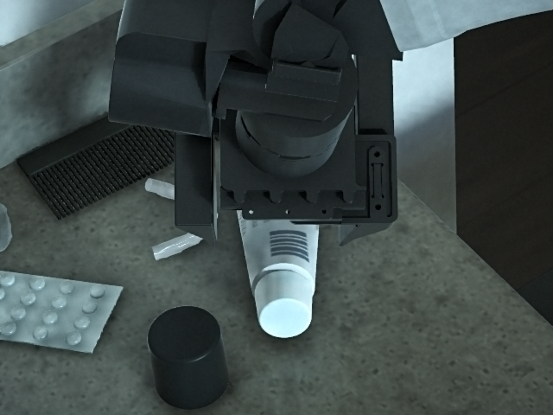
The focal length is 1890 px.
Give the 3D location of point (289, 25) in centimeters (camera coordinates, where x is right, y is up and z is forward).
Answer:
(0.6, 8.4, 86.8)

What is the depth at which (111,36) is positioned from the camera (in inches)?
47.07

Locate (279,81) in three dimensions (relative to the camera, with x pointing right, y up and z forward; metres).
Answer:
(0.001, 0.060, 0.895)

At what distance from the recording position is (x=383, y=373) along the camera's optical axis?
107.7cm

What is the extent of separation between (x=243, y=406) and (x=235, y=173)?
0.451ft

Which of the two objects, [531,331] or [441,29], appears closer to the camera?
[441,29]

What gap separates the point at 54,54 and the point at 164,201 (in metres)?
0.115

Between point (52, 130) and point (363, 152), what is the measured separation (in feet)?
0.827

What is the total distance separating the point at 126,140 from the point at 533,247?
1.108 meters

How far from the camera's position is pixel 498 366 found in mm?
1074

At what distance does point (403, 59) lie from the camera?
55.79 inches

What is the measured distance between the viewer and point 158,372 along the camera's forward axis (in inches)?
41.53

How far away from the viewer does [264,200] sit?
103.3 cm

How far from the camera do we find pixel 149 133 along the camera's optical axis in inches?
48.04

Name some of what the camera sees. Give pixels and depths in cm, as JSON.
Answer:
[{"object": "blister pack", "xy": [34, 316], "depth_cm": 112.2}, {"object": "black comb", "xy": [65, 151], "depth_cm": 121.0}, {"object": "black cap", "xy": [200, 360], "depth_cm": 104.0}, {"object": "retainer", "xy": [161, 252], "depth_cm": 114.3}]

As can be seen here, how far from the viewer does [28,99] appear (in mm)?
1187

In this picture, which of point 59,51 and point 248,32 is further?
point 59,51

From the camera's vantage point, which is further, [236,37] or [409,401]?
[409,401]
